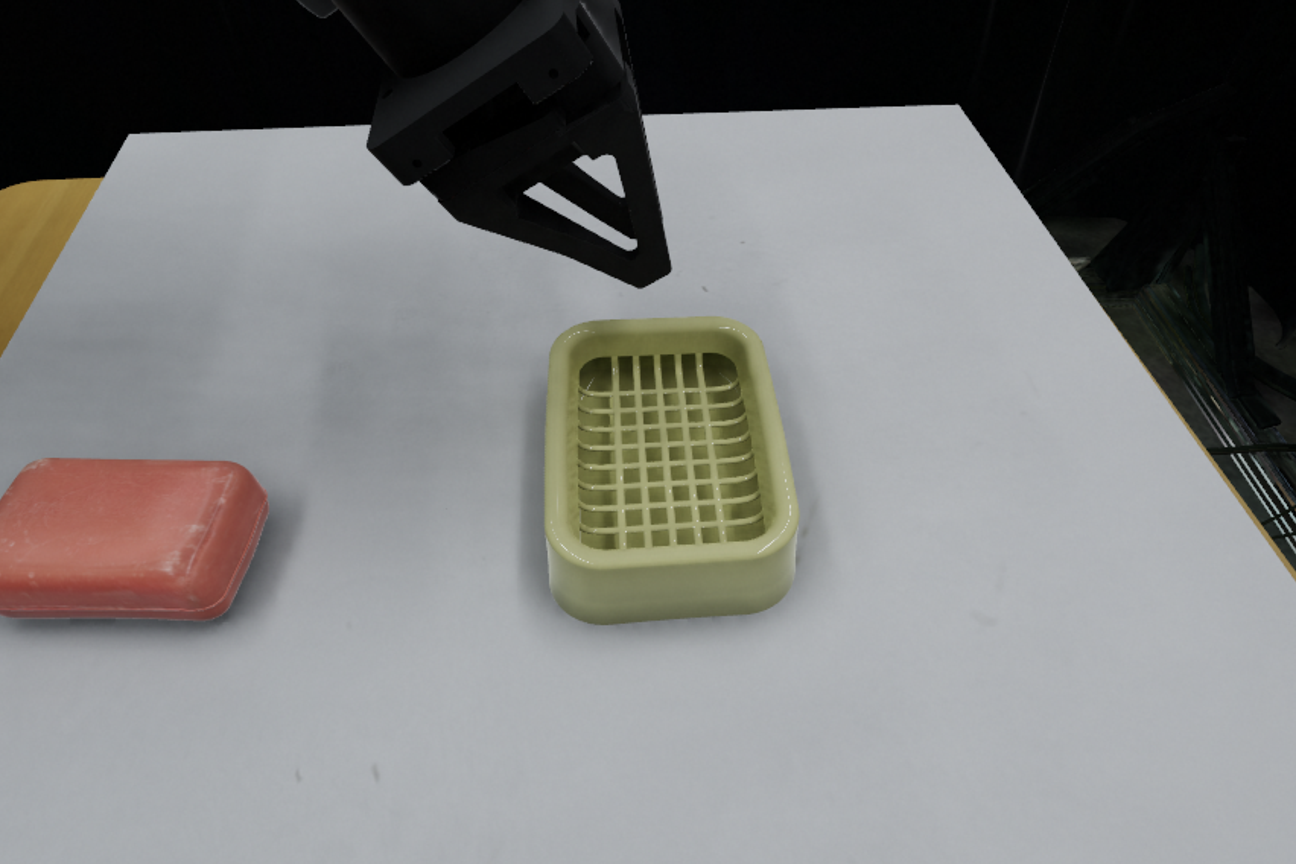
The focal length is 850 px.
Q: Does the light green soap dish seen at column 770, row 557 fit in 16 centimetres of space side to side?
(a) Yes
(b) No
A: a
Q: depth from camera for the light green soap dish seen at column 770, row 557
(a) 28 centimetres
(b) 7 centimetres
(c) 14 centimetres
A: a
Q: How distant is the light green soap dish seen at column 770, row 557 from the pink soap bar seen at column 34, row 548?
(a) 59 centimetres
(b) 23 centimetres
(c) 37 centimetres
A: b
